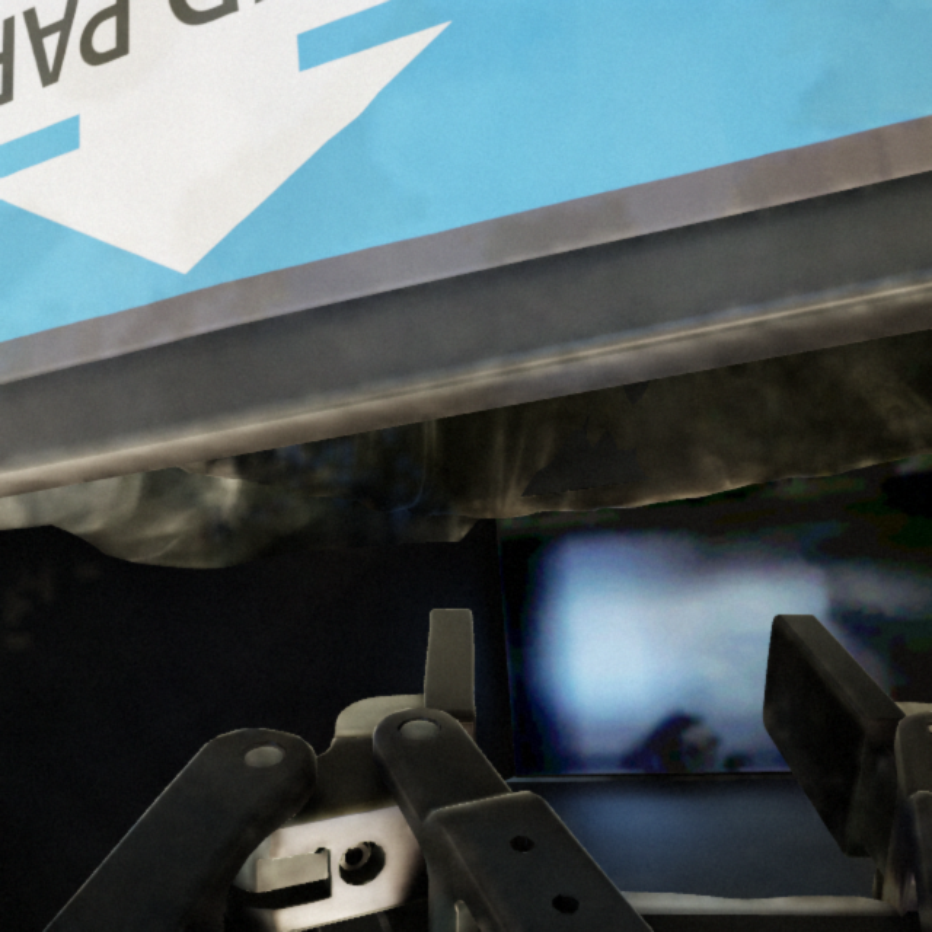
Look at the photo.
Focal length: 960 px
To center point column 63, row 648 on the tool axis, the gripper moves 17.9 cm left and 8.8 cm down.
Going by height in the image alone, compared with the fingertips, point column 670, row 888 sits lower.
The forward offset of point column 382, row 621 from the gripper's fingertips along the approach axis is 40.3 cm.
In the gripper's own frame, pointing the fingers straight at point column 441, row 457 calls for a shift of 3.4 cm left and 6.0 cm down.
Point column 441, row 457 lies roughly 37.8 cm from the fingertips.
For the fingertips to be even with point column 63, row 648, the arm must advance 19.0 cm.
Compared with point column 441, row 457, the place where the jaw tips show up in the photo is lower.
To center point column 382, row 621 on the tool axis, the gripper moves 7.2 cm left and 17.3 cm down.
